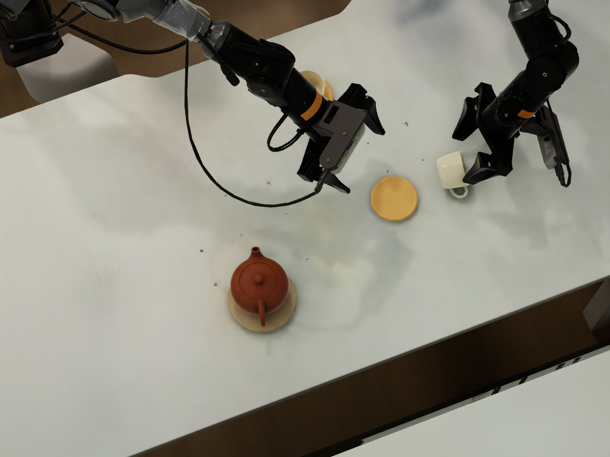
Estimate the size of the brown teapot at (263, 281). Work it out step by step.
Actual size ≈ 8.7 cm
Edges: (241, 308), (278, 263)
Size in the image = √((278 − 241)² + (308 − 263)²) = 58 px
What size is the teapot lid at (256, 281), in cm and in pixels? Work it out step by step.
Actual size ≈ 5.7 cm
Edges: (239, 281), (277, 281)
Size in the image = 277 − 239 = 38 px
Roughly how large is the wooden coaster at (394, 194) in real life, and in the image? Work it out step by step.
Actual size ≈ 7.3 cm
Edges: (370, 199), (417, 199)
Size in the image = 417 − 370 = 47 px
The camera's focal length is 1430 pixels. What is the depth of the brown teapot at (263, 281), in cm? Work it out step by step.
Distance from the camera = focal length × actual size / size in the image = 1430 × 8.7 / 58 = 214.5 cm
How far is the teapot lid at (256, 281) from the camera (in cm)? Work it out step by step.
Distance from the camera = focal length × actual size / size in the image = 1430 × 5.7 / 38 = 214.5 cm
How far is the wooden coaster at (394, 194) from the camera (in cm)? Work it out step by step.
Distance from the camera = focal length × actual size / size in the image = 1430 × 7.3 / 47 = 222.1 cm
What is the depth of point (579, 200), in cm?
224.0
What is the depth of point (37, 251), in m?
2.23
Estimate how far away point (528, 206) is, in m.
2.24
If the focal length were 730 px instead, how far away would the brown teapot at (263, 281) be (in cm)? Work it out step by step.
Distance from the camera = focal length × actual size / size in the image = 730 × 8.7 / 58 = 109.5 cm
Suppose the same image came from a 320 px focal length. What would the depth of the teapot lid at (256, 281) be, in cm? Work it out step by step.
Distance from the camera = focal length × actual size / size in the image = 320 × 5.7 / 38 = 48.0 cm
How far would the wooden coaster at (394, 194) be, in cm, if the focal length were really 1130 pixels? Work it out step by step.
Distance from the camera = focal length × actual size / size in the image = 1130 × 7.3 / 47 = 175.5 cm
